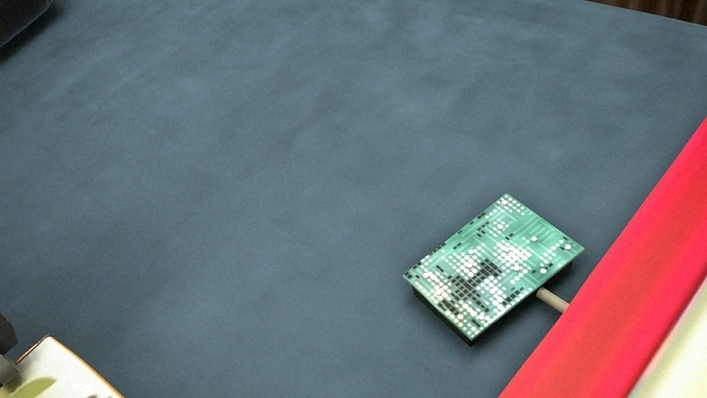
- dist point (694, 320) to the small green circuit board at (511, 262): 58 millimeters
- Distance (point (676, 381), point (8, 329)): 191 millimeters
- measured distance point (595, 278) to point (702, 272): 33 millimeters
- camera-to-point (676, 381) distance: 178 millimeters
